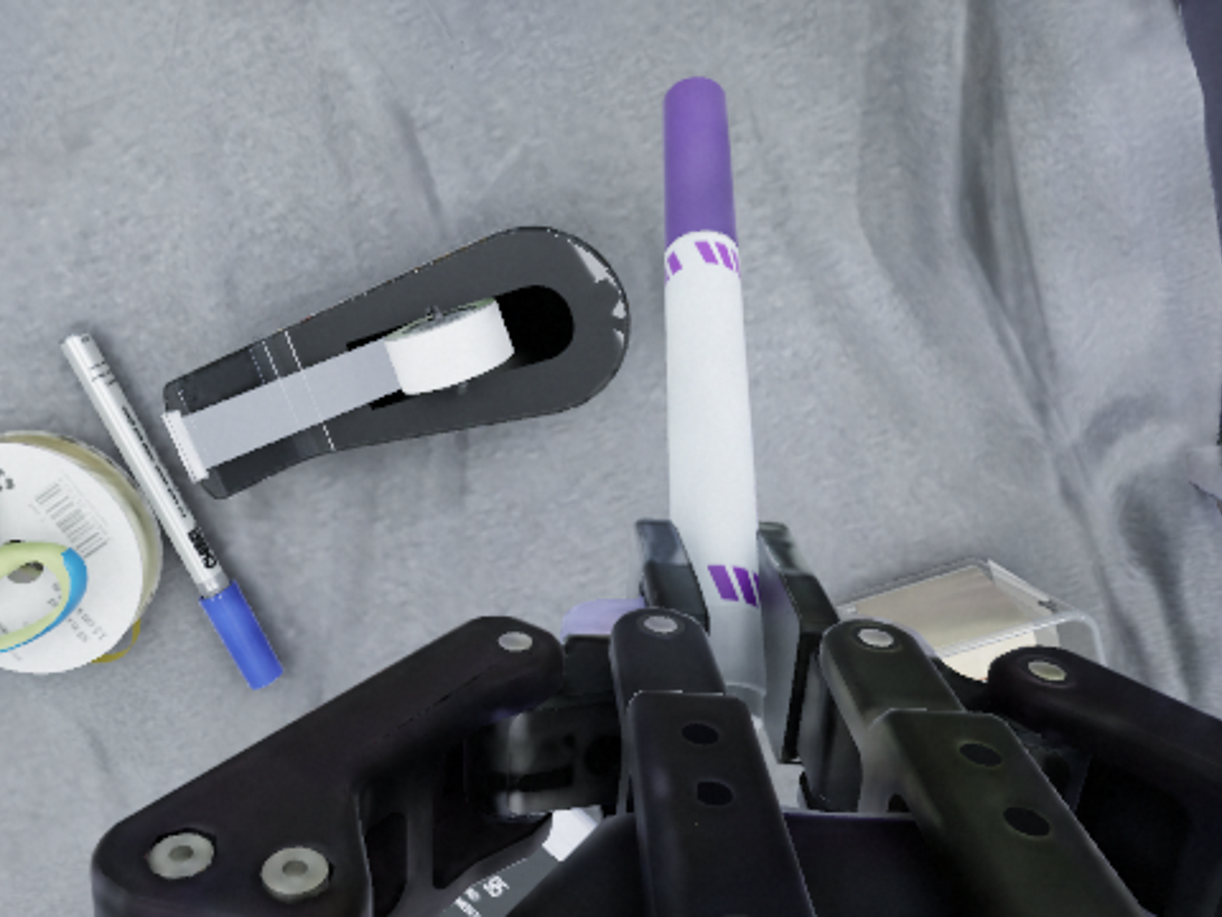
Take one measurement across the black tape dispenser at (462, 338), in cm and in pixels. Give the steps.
Real size ≈ 15.8 cm
Opposite edges: (163, 415), (625, 297)
Size in the image = √((625 - 163)² + (415 - 297)²) = 477 px
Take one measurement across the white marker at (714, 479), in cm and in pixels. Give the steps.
Real size ≈ 1.4 cm
Opposite edges: (669, 482), (755, 478)
Size in the image = √((755 - 669)² + (482 - 478)²) = 86 px
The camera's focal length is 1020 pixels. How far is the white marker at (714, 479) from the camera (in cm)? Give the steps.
Distance from the camera = focal length · real size / size in the image = 1020 · 1.4 / 86 = 16.6 cm
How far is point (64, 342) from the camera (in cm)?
39.2
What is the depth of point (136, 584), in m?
0.41
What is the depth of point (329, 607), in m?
0.43
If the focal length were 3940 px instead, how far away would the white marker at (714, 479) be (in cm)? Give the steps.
Distance from the camera = focal length · real size / size in the image = 3940 · 1.4 / 86 = 64.1 cm
